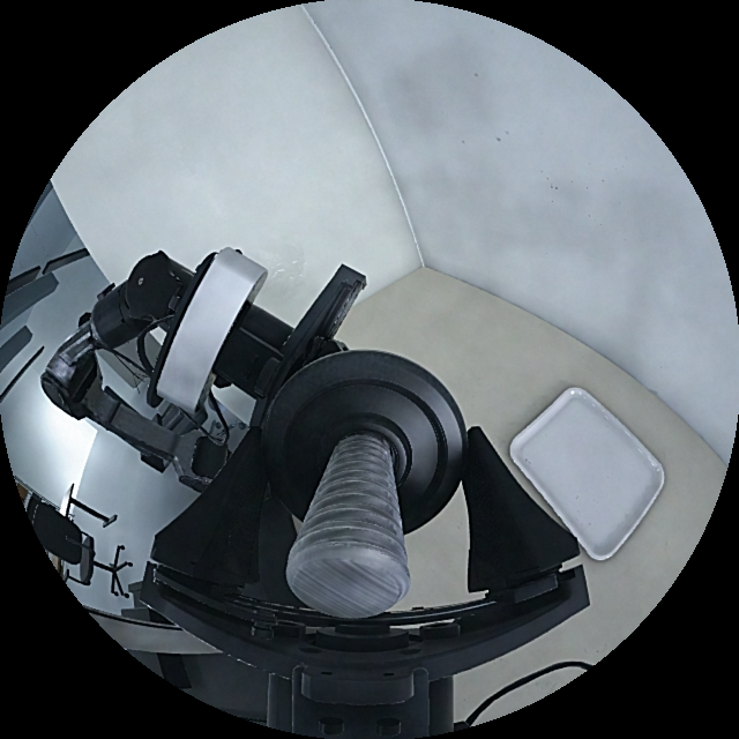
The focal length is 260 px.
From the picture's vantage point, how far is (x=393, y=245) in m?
0.79

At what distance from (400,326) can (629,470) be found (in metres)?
0.63

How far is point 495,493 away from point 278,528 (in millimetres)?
449

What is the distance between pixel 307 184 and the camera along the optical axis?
576 millimetres

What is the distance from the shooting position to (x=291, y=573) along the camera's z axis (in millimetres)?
35

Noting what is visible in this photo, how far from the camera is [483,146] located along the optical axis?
13.04 inches

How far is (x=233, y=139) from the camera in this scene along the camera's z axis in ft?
1.35

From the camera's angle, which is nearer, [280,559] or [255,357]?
[255,357]

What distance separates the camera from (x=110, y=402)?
0.24 metres

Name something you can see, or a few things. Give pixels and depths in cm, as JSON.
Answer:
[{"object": "silver dumbbell bar", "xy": [346, 579], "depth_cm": 3.4}, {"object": "black plate", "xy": [438, 423], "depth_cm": 10.1}, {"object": "white tray", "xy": [595, 492], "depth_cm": 24.9}]

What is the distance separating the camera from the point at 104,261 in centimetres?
40.5

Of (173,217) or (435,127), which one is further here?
(173,217)

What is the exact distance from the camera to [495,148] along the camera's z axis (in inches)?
12.33

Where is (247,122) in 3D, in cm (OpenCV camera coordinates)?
(-32.3, -65.4, 39.7)

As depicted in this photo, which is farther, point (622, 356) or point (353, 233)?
point (353, 233)

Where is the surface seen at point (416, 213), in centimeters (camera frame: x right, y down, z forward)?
(14.7, -49.3, 69.6)

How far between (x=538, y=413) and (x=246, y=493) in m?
0.46

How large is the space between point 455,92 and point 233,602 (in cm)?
68.2
